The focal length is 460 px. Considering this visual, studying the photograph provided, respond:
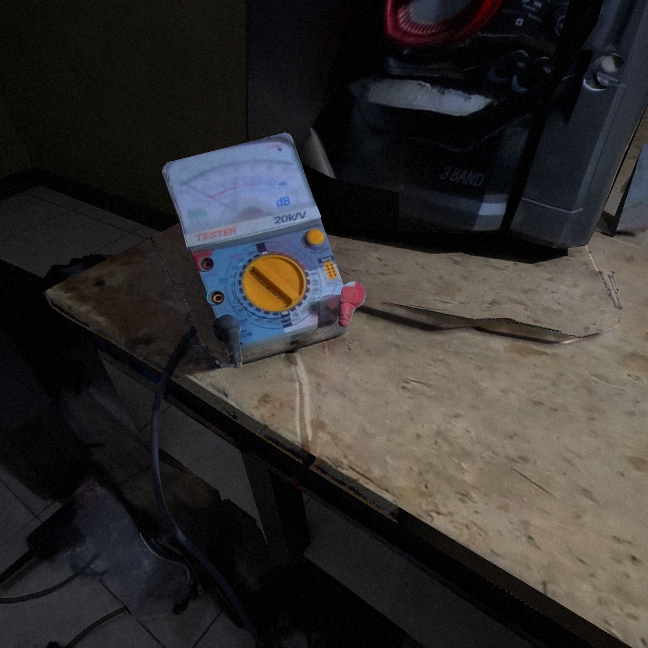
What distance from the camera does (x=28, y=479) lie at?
2.938 feet

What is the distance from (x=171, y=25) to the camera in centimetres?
121.0

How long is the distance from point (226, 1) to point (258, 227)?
105.1 cm

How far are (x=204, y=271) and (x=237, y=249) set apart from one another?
0.025 meters

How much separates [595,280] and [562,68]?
151 millimetres

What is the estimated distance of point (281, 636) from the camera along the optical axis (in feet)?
2.243

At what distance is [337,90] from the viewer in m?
0.373

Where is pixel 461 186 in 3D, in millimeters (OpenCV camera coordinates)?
(96, -96, 326)

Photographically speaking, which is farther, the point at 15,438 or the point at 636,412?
the point at 15,438

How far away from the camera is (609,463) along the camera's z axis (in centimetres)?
21.8

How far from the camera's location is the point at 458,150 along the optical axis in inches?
12.59

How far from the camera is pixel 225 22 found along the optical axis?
1.102 meters

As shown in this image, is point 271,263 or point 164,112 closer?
point 271,263

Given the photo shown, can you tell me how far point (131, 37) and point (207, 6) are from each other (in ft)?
1.150

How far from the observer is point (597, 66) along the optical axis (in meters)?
0.284

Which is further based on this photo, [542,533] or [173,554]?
[173,554]

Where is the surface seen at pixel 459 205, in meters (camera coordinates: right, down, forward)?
(0.096, -0.084, 0.330)
